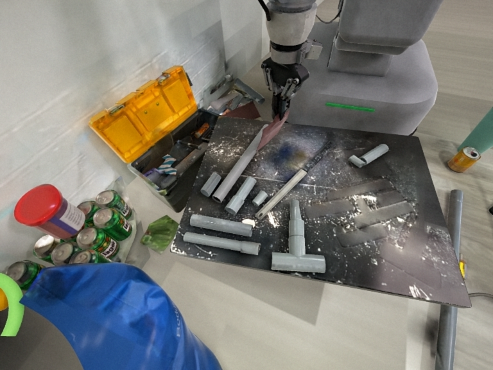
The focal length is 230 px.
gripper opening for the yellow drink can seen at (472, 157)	65 millimetres
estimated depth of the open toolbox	802 millimetres
